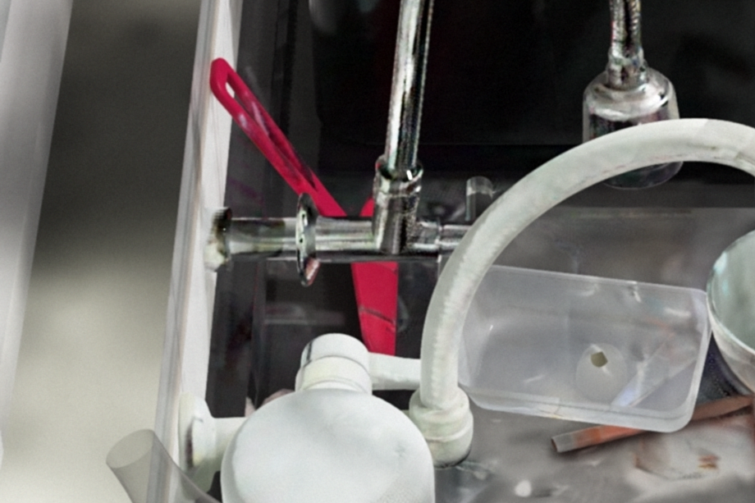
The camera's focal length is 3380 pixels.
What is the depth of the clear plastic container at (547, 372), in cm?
211.2
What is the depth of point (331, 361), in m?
1.75
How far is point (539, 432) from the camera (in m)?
2.10
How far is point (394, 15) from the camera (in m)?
2.01
